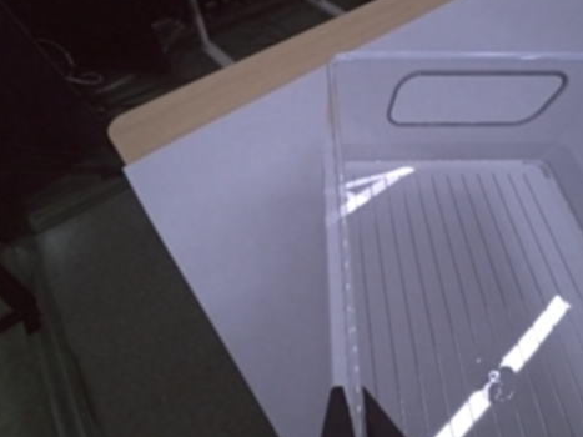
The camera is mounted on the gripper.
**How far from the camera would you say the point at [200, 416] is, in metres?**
0.717 metres

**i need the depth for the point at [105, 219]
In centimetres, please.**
101.8 centimetres

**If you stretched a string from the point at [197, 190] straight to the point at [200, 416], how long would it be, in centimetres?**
72.6 centimetres

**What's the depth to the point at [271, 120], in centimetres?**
26.2 centimetres

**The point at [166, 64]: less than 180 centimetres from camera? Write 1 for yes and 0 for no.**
1

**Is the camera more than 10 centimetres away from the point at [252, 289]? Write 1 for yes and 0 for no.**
1

